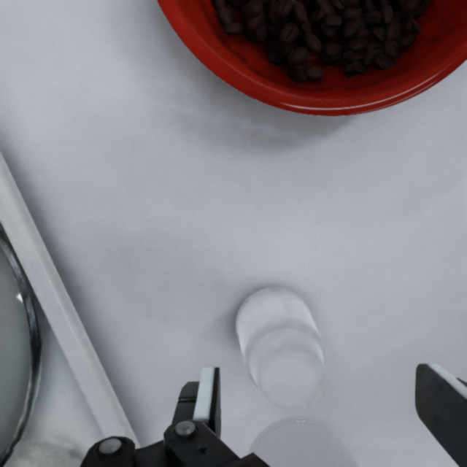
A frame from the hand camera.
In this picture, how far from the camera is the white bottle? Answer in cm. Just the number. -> 17.0
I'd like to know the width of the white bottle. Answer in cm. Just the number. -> 3.9
